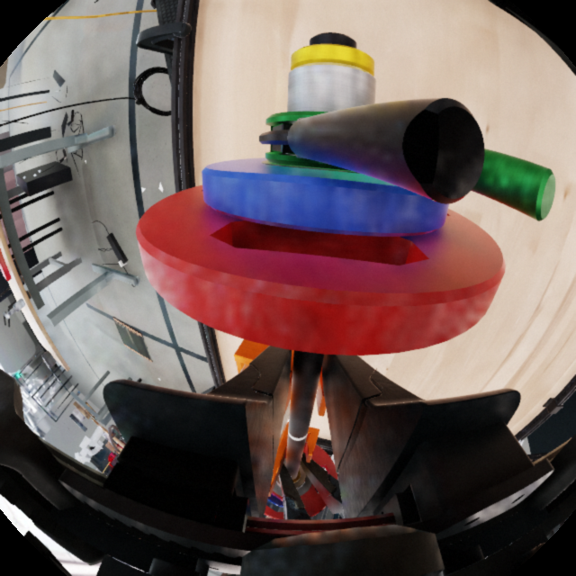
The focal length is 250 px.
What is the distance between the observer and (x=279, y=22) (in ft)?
0.518

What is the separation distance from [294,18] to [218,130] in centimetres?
16.2

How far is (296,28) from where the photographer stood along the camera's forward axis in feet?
0.523

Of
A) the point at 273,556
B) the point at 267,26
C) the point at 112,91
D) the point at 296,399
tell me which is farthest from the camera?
the point at 112,91

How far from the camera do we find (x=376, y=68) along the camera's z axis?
16.6 cm

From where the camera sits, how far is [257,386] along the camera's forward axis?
2.38 inches

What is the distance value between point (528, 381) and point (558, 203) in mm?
312

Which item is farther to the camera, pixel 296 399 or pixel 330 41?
pixel 296 399

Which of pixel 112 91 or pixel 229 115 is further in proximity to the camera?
pixel 112 91

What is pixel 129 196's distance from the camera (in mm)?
1385

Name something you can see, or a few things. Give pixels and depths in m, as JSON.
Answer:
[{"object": "collar", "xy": [389, 147], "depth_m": 0.015}]

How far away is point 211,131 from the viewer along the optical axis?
0.251 meters

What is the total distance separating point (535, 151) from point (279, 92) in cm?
28.6

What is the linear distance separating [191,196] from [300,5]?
285mm

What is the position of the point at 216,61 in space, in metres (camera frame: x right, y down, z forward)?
(-0.084, -0.265, 0.199)

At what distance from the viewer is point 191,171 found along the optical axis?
279 millimetres

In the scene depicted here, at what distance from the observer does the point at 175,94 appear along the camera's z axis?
0.704 feet

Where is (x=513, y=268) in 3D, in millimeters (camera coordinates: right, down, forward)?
(272, -23, 215)
